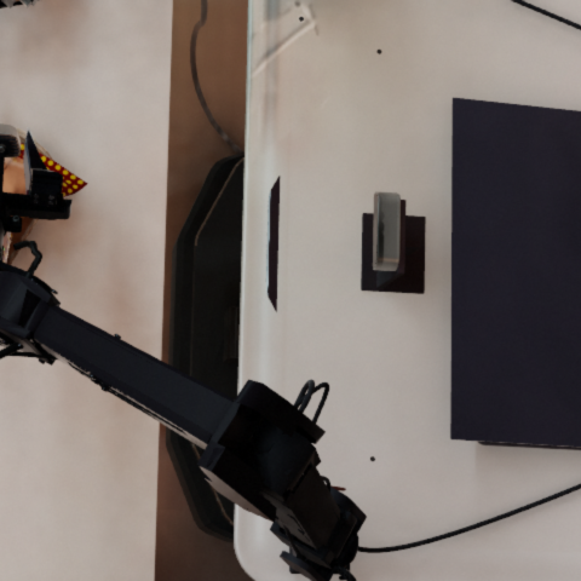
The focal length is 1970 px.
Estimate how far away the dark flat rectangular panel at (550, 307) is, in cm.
206.2
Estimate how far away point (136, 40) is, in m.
2.05
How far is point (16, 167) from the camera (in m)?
1.91
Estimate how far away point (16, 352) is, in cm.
166.6
